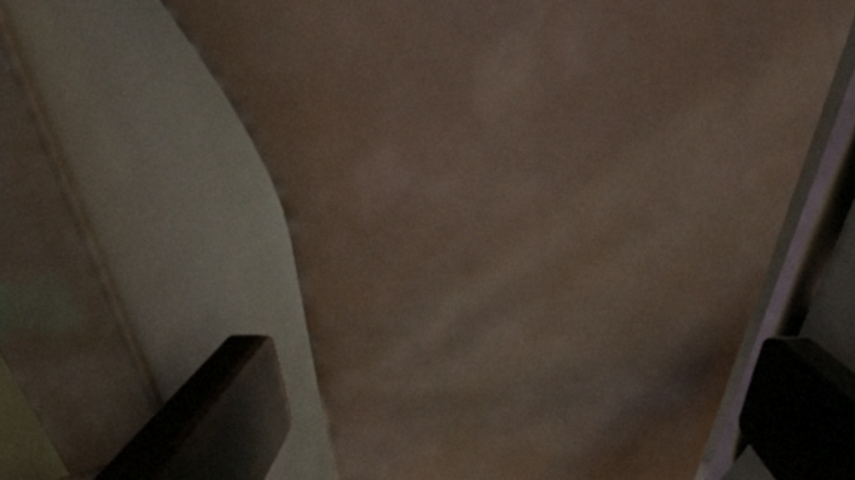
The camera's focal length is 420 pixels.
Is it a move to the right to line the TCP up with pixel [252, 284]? no
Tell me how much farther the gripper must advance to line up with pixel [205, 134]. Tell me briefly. Something like 0.6 in.
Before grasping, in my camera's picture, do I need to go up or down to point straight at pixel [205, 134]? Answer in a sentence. Shift up.
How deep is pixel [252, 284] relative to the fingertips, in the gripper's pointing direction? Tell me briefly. Estimated 0.8 in.
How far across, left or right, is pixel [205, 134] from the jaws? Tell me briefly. Estimate: 2.5 in to the left.
